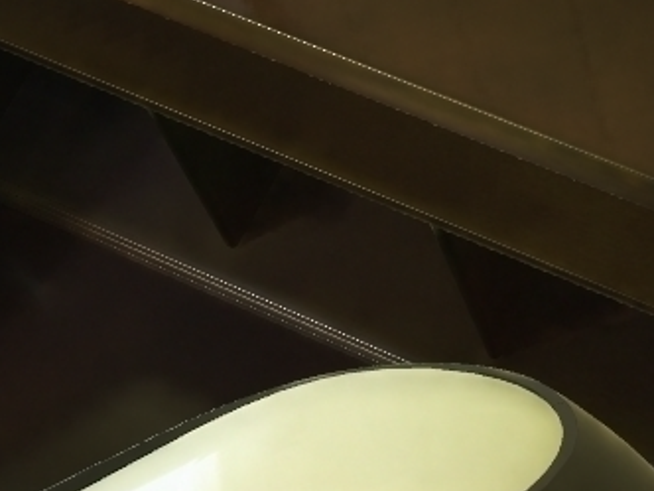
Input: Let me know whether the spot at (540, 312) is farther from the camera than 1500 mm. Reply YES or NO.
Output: NO
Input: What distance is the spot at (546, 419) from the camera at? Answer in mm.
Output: around 374 mm
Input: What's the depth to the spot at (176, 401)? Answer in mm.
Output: around 1055 mm
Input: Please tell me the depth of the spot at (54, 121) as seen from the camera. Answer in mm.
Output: around 1116 mm
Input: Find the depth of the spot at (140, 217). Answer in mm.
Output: around 1087 mm
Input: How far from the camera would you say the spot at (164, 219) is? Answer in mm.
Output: around 1085 mm
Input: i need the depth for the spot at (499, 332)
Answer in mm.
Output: around 1015 mm
